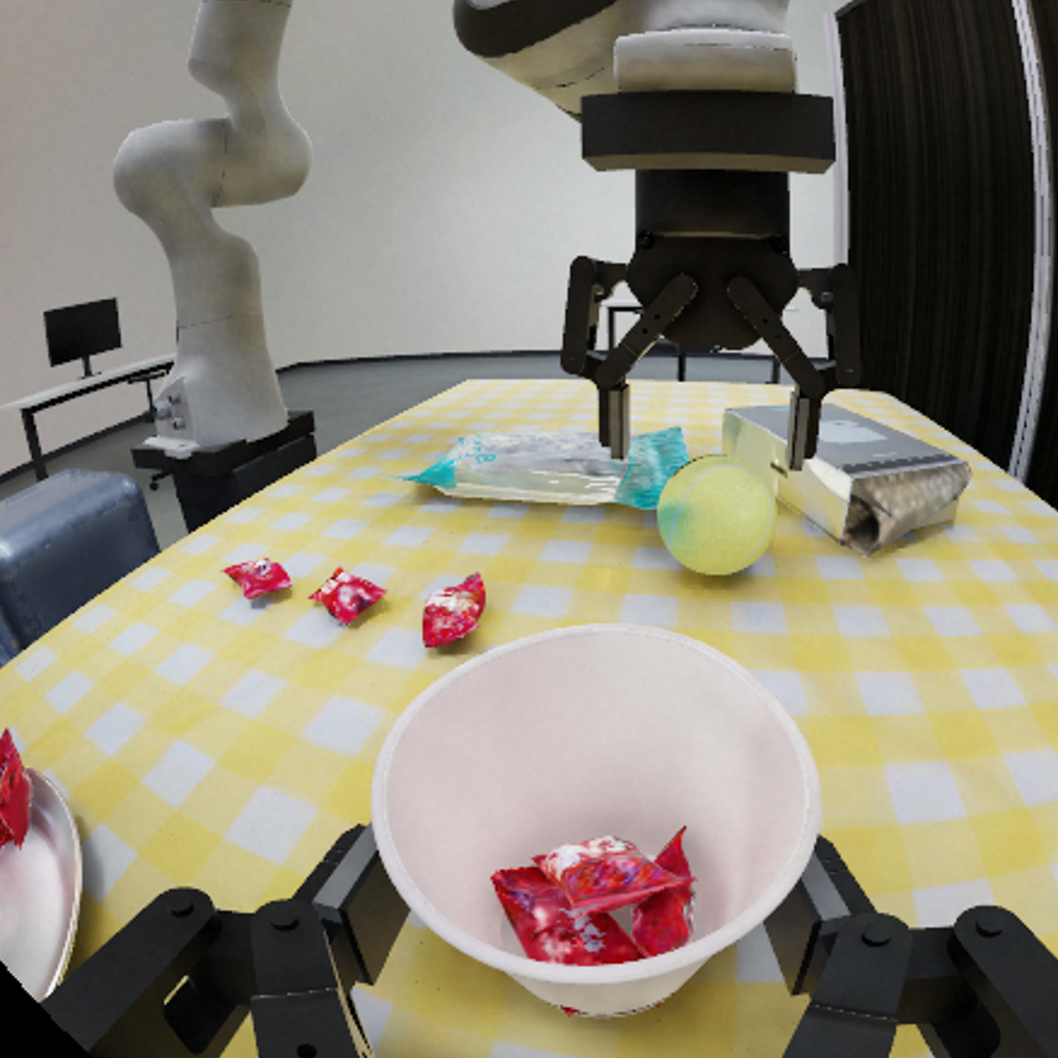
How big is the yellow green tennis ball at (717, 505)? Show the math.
Physical size ≈ 6.3 cm
Endpoints: (717, 454), (717, 574)
Size in the image = 574 − 454 = 120 px
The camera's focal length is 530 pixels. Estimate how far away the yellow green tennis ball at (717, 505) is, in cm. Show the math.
Distance from the camera = focal length × physical size ÷ size in the image = 530 × 6.3 ÷ 120 = 27.8 cm
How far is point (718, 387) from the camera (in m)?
0.80
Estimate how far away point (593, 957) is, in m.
0.09
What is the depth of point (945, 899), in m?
0.10
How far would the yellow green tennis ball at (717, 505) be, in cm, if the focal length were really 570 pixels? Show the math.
Distance from the camera = focal length × physical size ÷ size in the image = 570 × 6.3 ÷ 120 = 29.9 cm
